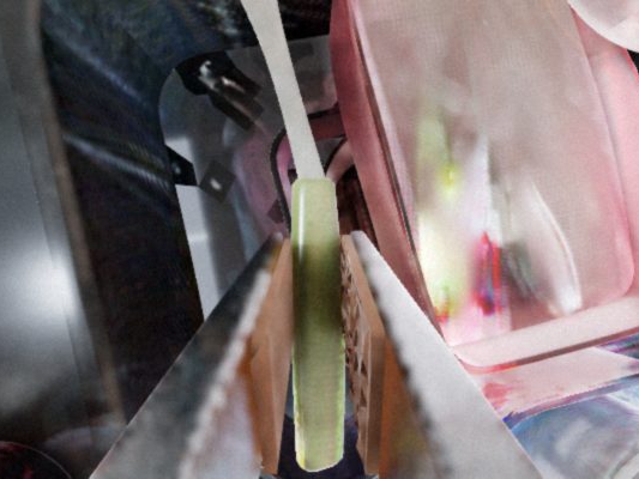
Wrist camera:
Prompt: What's the distance from my viewpoint to the green handled utensil located at [311, 375]? Answer in a sentence.
Response: From the viewpoint of this photo, the green handled utensil located at [311, 375] is 82 mm away.

Prompt: depth from camera for pixel [6, 89]
Answer in a sentence.
Response: Relative to the camera, pixel [6, 89] sits at a depth of 138 mm.

Prompt: Estimate depth: pixel [351, 237]. Answer in a sentence.
Response: From the lens, pixel [351, 237] is about 83 mm away.

Prompt: Which one's nearer, pixel [339, 442] or pixel [106, 134]? Answer in a sentence.
Response: Of pixel [339, 442] and pixel [106, 134], the shallower in depth is pixel [339, 442].

